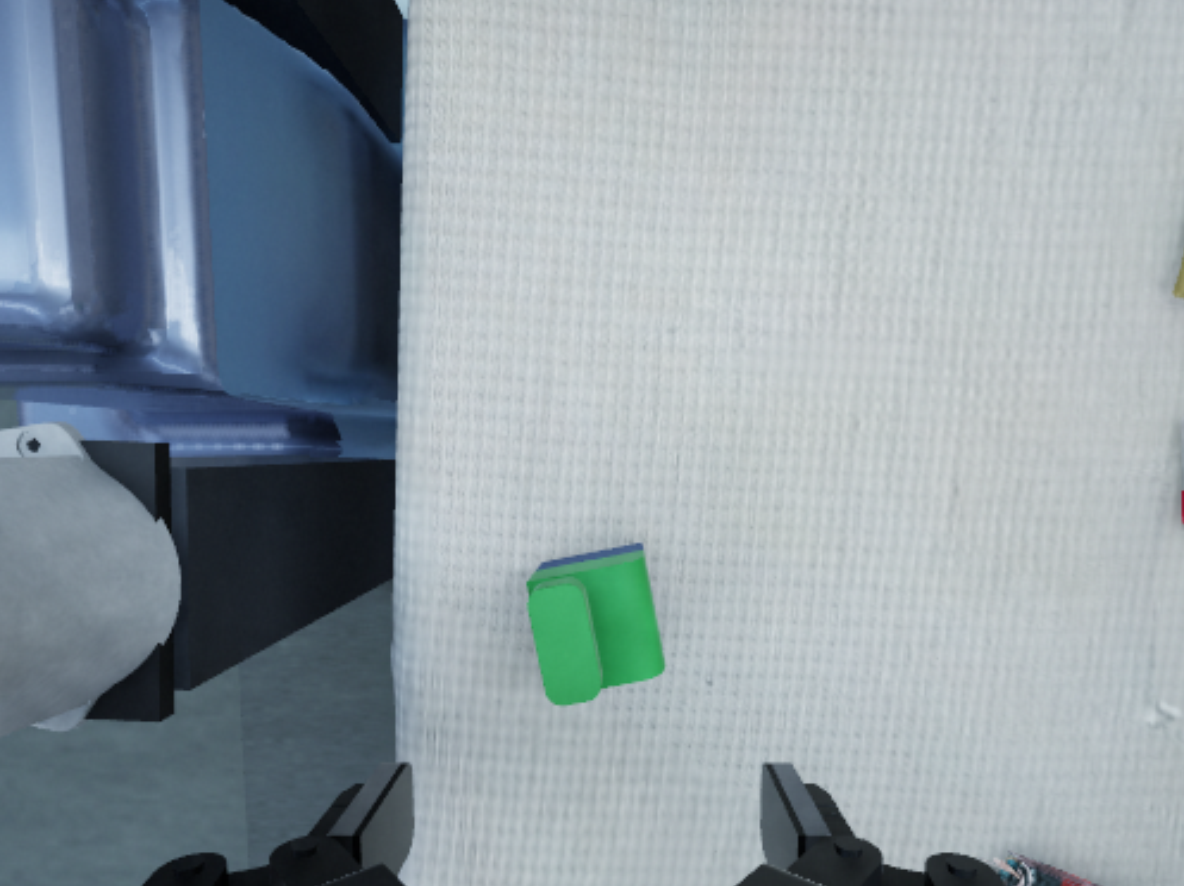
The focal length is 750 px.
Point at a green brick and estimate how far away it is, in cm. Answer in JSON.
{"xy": [601, 641], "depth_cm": 39.1}
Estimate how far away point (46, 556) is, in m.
0.377
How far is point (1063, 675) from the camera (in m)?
0.466
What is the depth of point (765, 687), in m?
0.469
